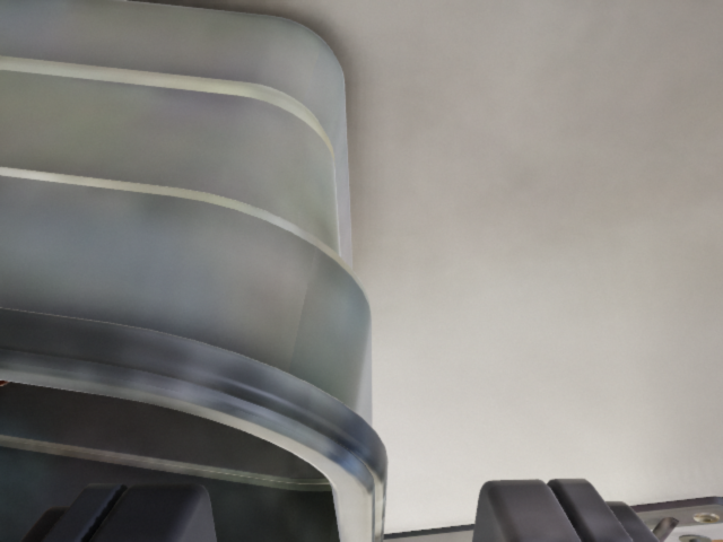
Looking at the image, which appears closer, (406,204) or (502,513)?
(502,513)

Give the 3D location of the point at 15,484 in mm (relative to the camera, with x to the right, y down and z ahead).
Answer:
(-73, 45, 161)

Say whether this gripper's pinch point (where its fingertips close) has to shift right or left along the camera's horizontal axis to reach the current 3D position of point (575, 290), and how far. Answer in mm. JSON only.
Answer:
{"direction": "right", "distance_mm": 46}

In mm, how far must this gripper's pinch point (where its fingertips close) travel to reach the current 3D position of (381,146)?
59

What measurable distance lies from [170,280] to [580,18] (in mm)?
65

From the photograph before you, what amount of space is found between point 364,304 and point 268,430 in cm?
2.4

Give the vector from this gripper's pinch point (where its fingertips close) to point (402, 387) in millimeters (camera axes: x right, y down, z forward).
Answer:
(14, -3, 100)

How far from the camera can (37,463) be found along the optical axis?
0.538 ft

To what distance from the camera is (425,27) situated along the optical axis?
0.11m

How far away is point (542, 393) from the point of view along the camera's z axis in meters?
0.20

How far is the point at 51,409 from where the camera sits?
0.17 m

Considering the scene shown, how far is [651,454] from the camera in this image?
22.5cm

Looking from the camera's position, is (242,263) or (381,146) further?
(381,146)

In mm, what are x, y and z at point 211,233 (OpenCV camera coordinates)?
(-15, -4, 75)

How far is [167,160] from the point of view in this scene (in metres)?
0.09

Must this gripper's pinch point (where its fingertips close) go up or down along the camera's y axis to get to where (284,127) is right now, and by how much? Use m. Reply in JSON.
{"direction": "up", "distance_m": 0.053}

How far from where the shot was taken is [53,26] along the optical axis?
0.10 m

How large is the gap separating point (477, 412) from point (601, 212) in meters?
0.10

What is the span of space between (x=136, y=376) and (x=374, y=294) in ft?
0.36

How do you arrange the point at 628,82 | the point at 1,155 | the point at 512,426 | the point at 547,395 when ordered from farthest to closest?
the point at 512,426
the point at 547,395
the point at 628,82
the point at 1,155

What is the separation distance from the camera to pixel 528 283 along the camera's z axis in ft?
0.52

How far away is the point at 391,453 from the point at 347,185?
0.499ft

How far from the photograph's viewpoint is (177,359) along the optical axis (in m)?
0.06

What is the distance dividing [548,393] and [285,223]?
0.14 m

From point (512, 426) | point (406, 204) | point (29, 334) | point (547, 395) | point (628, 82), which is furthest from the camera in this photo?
point (512, 426)

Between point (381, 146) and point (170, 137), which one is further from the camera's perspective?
point (381, 146)

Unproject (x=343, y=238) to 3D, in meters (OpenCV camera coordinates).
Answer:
(-0.003, -0.006, 0.136)
